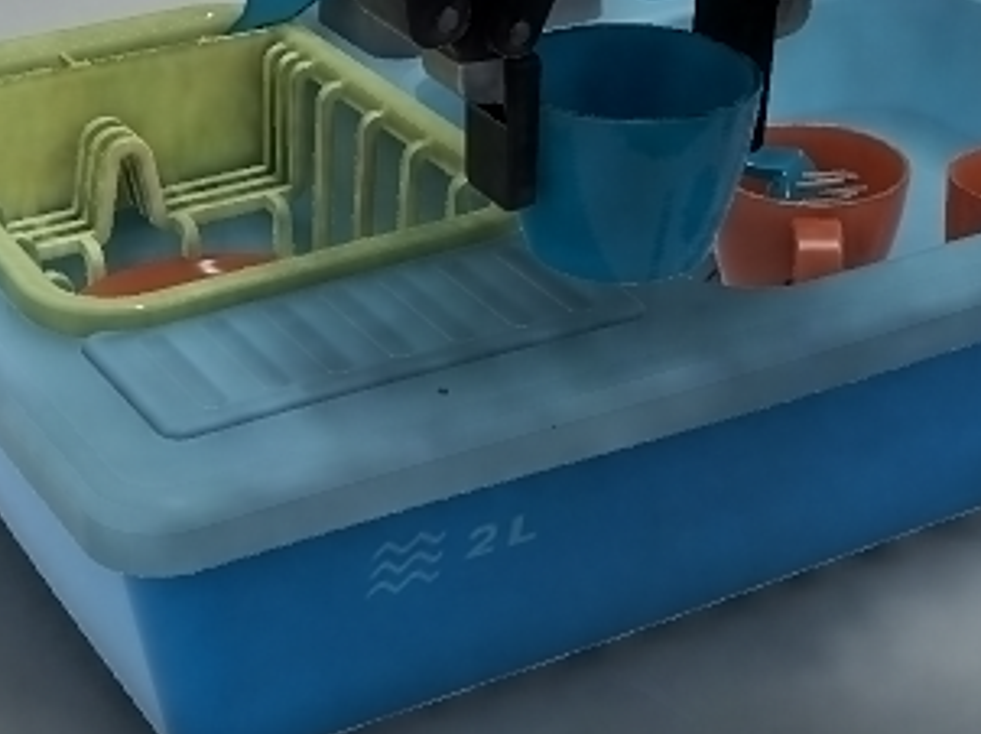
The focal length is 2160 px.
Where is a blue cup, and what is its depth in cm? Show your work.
Position in the image: (680, 95)
Edges: (539, 144), (743, 164)
Apparent span = sqrt((743 - 539)**2 + (164 - 144)**2) = 205 px
True span ~ 4.6 cm
Distance = focal length * true span / apparent span = 2160 * 4.6 / 205 = 48.5 cm
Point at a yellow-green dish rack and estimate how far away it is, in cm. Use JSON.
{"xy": [8, 164], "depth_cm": 64.2}
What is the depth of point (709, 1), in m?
0.494
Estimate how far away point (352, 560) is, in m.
0.493
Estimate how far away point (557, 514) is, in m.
0.517
